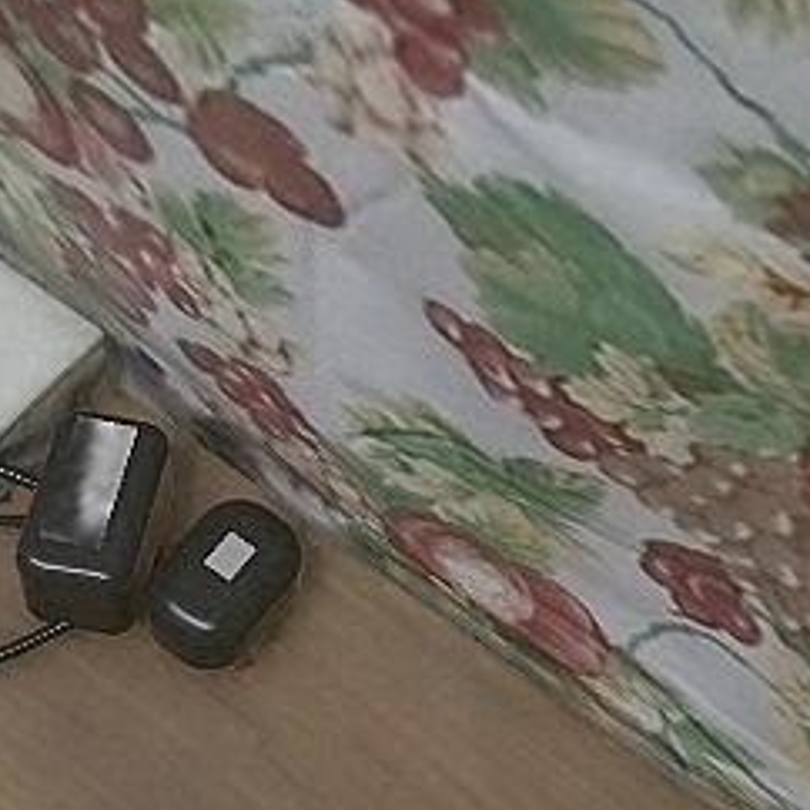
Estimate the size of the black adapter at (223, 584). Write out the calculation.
Actual size: about 6.5 cm
Edge pixels: (165, 649), (282, 519)
Apparent size = sqrt((282 - 165)^2 + (649 - 519)^2) = 175 px
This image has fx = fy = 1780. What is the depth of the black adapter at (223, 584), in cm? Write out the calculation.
Distance = focal length * actual size / apparent size = 1780 * 6.5 / 175 = 66.1 cm
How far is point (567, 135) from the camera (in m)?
0.419
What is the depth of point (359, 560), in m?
0.703
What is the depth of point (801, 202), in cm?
38.5
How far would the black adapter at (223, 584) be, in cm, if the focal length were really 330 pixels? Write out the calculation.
Distance = focal length * actual size / apparent size = 330 * 6.5 / 175 = 12.3 cm
